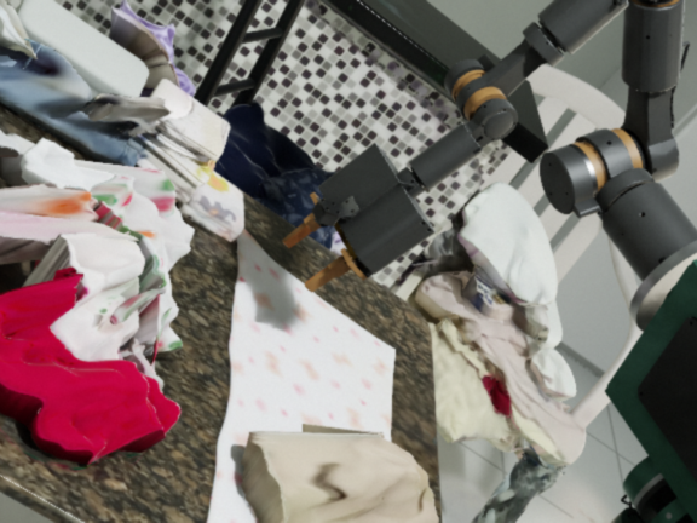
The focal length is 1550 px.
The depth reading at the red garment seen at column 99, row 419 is 147 cm.
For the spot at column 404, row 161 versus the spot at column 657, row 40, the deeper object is the spot at column 404, row 161.
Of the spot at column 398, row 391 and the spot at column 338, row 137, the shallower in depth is the spot at column 398, row 391.
